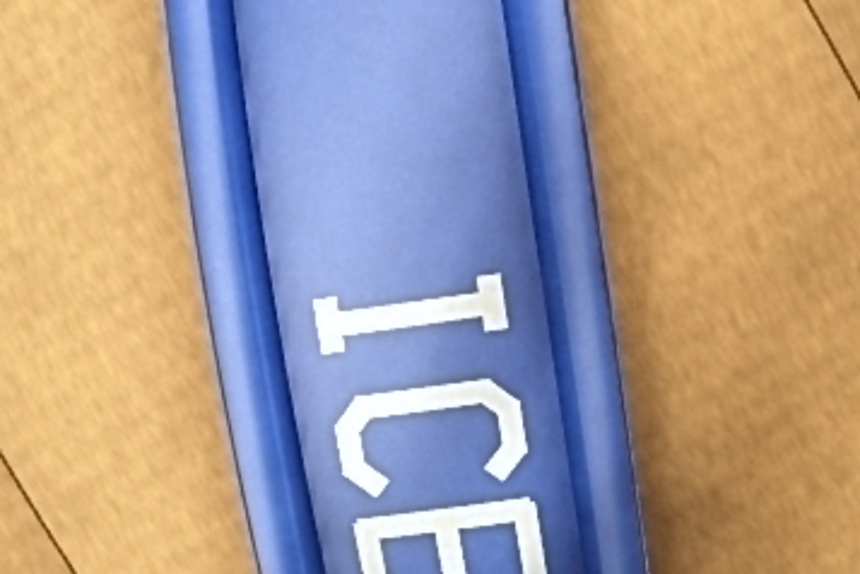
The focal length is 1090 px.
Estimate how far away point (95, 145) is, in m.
0.174
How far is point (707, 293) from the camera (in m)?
0.179
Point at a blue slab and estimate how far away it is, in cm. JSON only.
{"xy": [461, 391], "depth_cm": 16.9}
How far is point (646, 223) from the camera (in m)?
0.178
